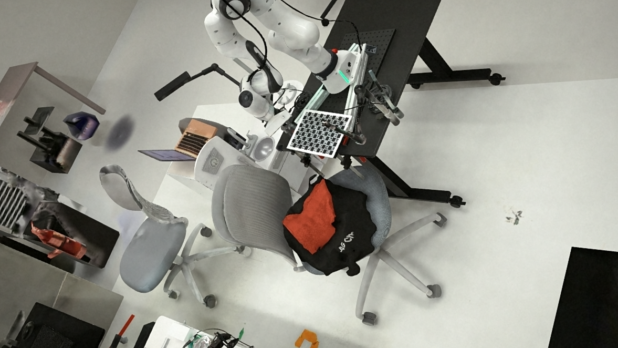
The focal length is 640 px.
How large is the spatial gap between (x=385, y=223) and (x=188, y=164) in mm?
1149

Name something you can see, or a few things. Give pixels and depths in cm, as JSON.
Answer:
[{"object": "grey office chair", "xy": [252, 192], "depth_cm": 290.4}, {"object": "laptop", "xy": [184, 147], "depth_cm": 341.1}, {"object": "red towel", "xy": [316, 212], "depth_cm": 274.3}, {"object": "black bag", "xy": [348, 234], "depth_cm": 265.8}]

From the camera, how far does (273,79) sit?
8.710 ft

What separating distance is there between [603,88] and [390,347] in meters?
1.586

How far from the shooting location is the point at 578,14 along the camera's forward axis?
3.307 metres

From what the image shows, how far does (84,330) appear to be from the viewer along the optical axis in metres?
3.477

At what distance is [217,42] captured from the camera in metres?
2.534

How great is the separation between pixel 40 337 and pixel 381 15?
2604mm

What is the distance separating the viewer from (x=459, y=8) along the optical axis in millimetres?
3881

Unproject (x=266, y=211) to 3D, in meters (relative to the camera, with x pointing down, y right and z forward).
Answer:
(0.170, -0.191, 2.911)

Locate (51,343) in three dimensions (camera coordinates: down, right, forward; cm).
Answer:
(94.4, -143.3, 357.9)

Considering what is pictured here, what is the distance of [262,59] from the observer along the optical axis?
8.572 ft

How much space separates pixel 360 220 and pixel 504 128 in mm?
1053

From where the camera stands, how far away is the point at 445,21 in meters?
3.903

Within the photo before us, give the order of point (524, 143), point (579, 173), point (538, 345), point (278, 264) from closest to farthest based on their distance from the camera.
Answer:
point (538, 345), point (579, 173), point (524, 143), point (278, 264)

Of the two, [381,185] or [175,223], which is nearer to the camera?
[381,185]

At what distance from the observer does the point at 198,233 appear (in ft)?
14.543

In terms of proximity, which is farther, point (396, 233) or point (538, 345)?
point (396, 233)
